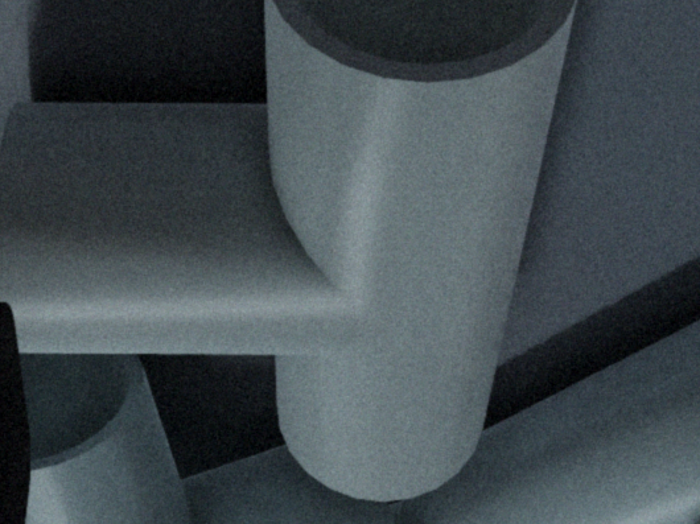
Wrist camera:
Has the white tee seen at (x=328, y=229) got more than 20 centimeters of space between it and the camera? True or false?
False
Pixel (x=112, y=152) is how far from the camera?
~13.0 centimeters
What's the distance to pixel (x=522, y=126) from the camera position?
~11.4 centimeters
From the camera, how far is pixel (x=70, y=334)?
~13.4 centimeters
